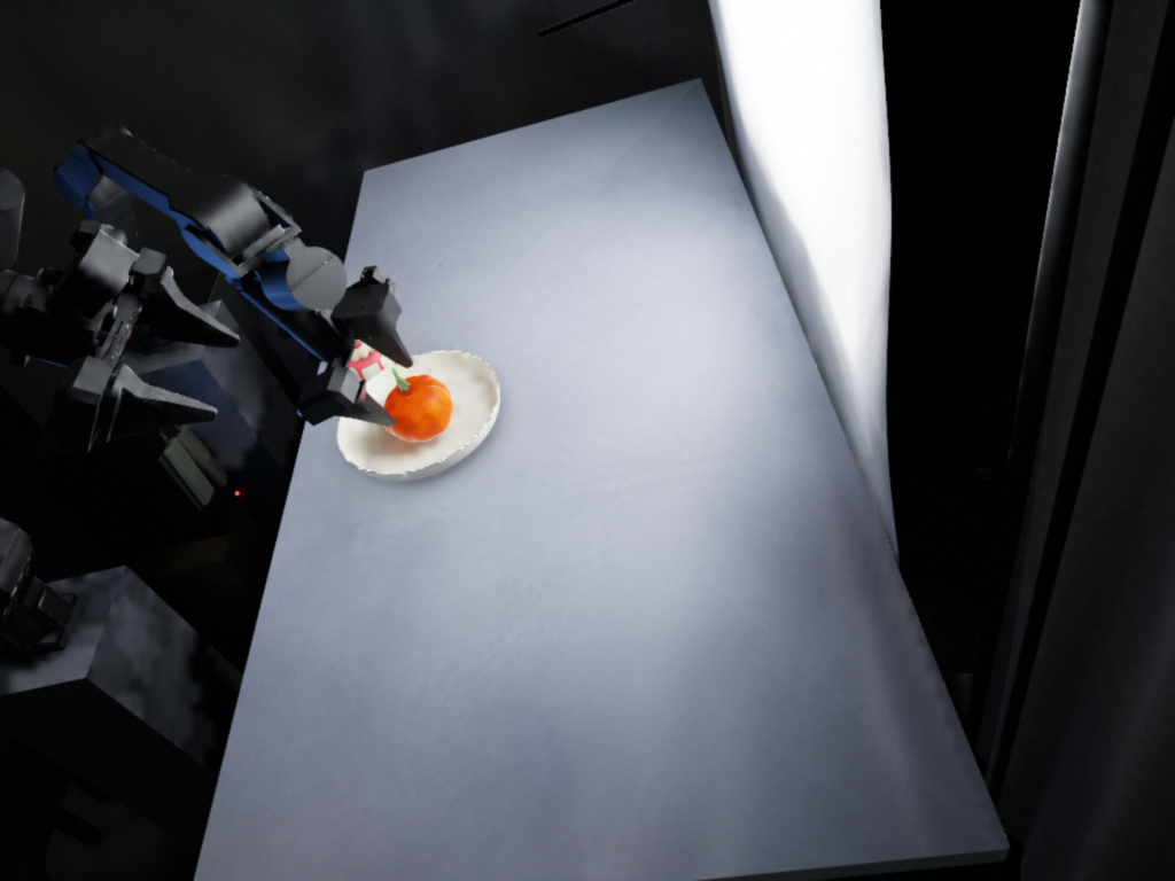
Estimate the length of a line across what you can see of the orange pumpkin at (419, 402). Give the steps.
Physical size ~ 7.8 cm
Endpoints: (411, 441), (426, 375)
Apparent size = sqrt((426 - 411)**2 + (441 - 375)**2) = 68 px
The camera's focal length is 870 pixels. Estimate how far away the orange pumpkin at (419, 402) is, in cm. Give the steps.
Distance from the camera = focal length * physical size / apparent size = 870 * 7.8 / 68 = 99.8 cm
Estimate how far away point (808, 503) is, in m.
0.811
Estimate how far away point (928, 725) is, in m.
0.648
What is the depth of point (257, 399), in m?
1.369
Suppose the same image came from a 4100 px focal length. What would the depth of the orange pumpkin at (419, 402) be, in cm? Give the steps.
Distance from the camera = focal length * physical size / apparent size = 4100 * 7.8 / 68 = 470.3 cm
